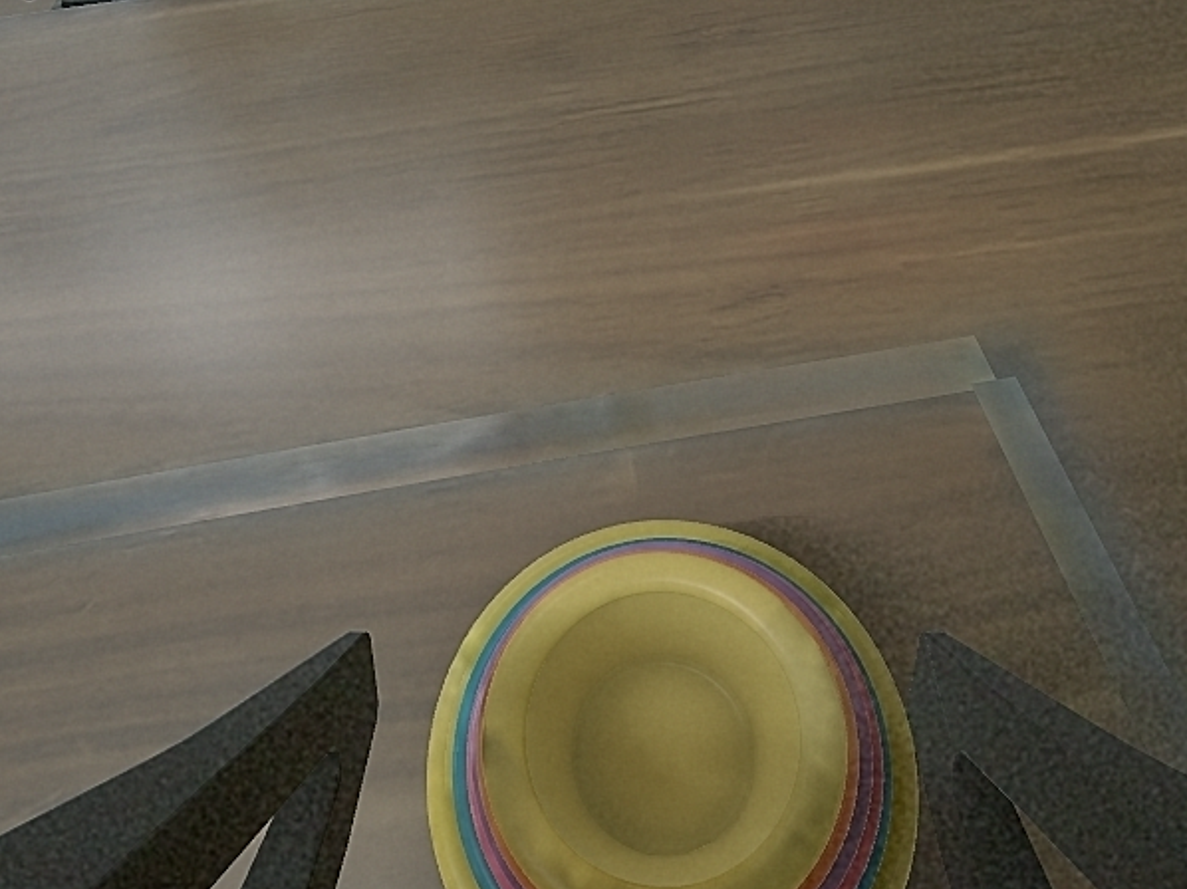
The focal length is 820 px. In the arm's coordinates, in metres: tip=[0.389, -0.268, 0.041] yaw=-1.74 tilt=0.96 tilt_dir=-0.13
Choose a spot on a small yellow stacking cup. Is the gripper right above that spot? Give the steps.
Small yellow stacking cup: at (622, 757)
Going straight down, the gripper lands at: (648, 730)
Error right in the image: about -0.004 m
Error up in the image: about -0.005 m
Image right, in the arm's axes = (cos(yaw), sin(yaw)) = (cos(-1.74), sin(-1.74)) = (-0.168, -0.986)
Image up, in the arm's axes = (-sin(yaw), cos(yaw)) = (0.986, -0.168)
Move = error right * image right + error up * image up = -0.004 * (-0.168, -0.986) + (-0.005) * (0.986, -0.168) = (-0.004, 0.005) m
Goal = tip + move = (0.389, -0.268) + (-0.004, 0.005) = (0.385, -0.263) m
Distance to move = sqrt((-0.004)^2 + 0.005^2) = 0.006 m
Lined up (within 0.02 m)? 0.006 < 0.02, so yes
